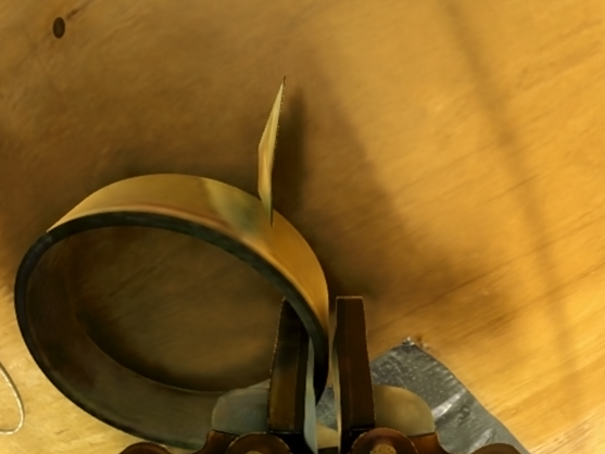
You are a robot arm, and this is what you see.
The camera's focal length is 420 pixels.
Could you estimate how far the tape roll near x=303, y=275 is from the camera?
9.1 cm
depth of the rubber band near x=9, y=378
14.0 cm
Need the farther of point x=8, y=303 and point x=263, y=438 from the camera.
Point x=8, y=303
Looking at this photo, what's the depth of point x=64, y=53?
9.2 cm
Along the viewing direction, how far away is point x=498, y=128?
9.8 cm
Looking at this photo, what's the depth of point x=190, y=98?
9.7 cm
